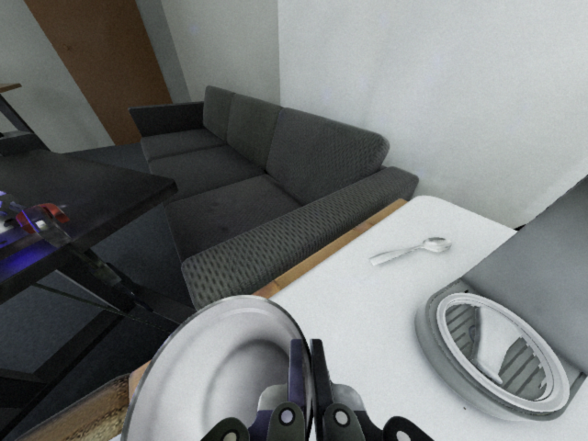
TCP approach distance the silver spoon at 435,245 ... 202 mm
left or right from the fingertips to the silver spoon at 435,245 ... right
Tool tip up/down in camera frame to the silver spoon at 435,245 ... up
